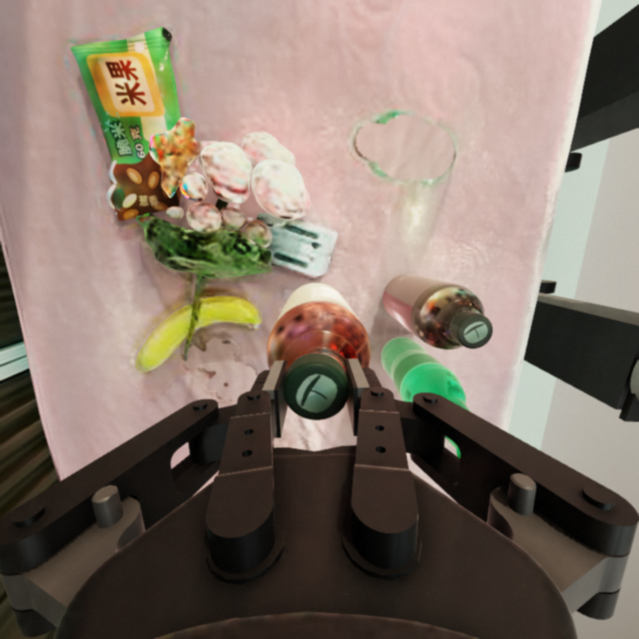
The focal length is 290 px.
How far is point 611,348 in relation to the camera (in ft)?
1.57

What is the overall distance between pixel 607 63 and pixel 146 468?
86.4 cm

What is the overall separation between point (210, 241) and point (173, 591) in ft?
1.14

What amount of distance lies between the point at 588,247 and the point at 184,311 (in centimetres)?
146.4

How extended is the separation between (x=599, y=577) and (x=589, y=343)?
0.63m

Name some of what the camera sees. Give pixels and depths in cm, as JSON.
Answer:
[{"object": "yellow banana", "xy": [155, 349], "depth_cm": 38.1}, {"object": "flower bouquet", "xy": [250, 258], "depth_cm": 35.3}, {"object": "brown bottle", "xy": [426, 304], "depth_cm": 26.0}]

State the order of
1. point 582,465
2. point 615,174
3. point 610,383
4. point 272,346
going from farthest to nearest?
point 582,465
point 615,174
point 610,383
point 272,346

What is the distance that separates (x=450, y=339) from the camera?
0.799ft

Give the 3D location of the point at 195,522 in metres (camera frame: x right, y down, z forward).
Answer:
(-0.026, 0.042, 0.059)

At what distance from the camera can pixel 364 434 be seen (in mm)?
77

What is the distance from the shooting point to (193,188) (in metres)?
0.30

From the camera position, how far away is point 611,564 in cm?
5.7

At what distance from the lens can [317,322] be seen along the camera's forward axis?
0.522 feet

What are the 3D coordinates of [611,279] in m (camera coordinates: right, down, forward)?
(1.177, -0.159, 1.157)

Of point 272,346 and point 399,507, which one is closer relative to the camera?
point 399,507

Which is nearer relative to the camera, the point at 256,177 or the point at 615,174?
the point at 256,177

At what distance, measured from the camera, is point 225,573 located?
0.160 ft

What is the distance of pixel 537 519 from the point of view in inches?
2.55
